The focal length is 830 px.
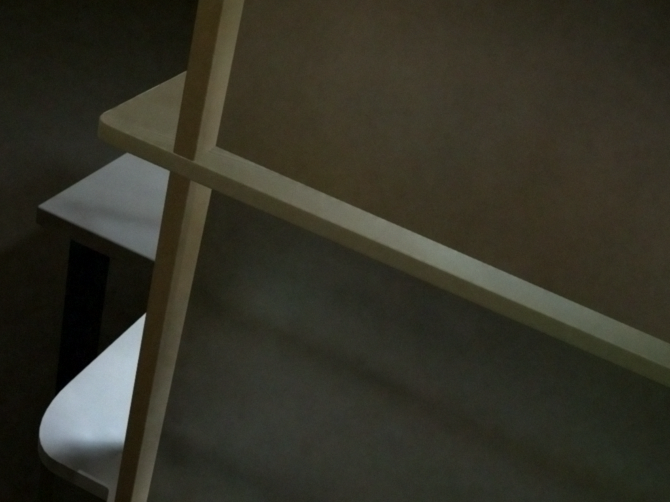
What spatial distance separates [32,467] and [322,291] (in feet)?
3.115

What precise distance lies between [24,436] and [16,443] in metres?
0.018

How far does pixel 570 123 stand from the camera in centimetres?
30.4

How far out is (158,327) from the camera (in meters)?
0.400

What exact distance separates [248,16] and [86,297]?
756 millimetres

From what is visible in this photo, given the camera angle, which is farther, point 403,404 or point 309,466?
point 309,466

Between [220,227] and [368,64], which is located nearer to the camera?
[368,64]

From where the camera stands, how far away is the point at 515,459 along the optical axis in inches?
15.17

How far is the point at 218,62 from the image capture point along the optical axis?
0.332 metres

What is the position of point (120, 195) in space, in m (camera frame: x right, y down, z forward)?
(-0.262, -0.068, 1.012)

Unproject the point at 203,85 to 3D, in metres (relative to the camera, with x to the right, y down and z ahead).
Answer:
(-0.052, -0.066, 0.332)

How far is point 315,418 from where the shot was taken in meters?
0.420

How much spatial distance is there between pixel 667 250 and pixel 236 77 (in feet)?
0.606

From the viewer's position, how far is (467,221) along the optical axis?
336mm

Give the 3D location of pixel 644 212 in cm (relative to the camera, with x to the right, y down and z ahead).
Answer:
(11.5, -1.4, 30.8)

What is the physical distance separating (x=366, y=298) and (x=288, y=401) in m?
0.080

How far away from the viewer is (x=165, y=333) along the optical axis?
40.5 centimetres

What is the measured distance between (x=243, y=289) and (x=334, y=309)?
0.047 meters

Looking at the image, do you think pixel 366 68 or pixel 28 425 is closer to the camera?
pixel 366 68

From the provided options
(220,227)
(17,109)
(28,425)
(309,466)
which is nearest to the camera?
(220,227)

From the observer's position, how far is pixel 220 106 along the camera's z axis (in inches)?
13.88

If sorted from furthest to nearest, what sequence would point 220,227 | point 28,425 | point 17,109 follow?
point 17,109, point 28,425, point 220,227

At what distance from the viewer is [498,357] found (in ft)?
1.197
